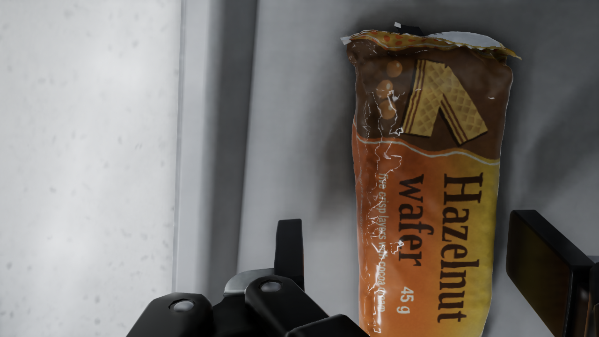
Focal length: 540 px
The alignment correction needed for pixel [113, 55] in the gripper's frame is 90 mm to the left and 54 mm up.
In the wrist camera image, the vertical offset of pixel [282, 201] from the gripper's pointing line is 5 mm up.
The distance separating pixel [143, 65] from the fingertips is 98 mm.
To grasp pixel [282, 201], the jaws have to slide left.
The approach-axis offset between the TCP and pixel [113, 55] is 20 mm.
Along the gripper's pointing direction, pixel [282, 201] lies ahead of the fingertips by 18 mm.
